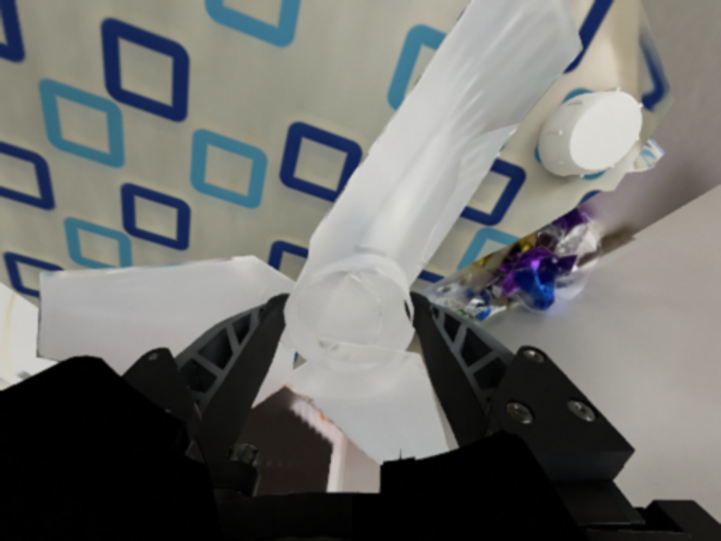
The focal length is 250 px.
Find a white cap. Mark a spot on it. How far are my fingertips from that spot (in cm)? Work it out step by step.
Where the fingertips would meet: pixel (349, 306), depth ~ 13.9 cm
White cap: pixel (599, 130), depth ~ 14.0 cm
Forward = object depth - fingertip depth = 14.0 - 13.9 = 0.1 cm
Right of the fingertips ~ 13.7 cm
Down from the fingertips ~ -9.6 cm
Distance = sqrt(forward**2 + right**2 + down**2) = sqrt(0.1**2 + 13.7**2 + (-9.6)**2) = 16.7 cm
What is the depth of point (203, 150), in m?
0.173
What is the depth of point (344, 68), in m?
0.151
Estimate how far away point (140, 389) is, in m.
0.064
